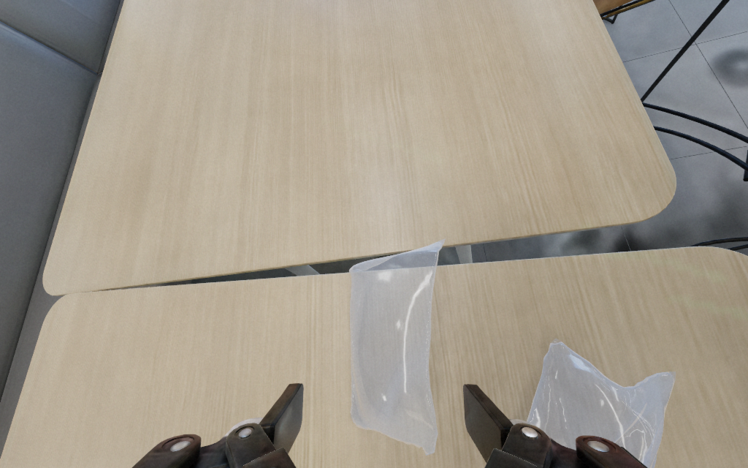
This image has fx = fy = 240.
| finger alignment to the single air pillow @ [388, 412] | Right: 0.7 cm / down: 3.5 cm |
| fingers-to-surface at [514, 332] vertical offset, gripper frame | Up: 1.0 cm |
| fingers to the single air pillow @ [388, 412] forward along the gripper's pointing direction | 4.4 cm |
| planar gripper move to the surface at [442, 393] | Right: 6.2 cm / down: 4.9 cm |
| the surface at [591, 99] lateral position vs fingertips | Right: 24.1 cm |
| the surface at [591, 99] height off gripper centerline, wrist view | Up: 26.0 cm |
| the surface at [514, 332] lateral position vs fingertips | Right: 13.1 cm |
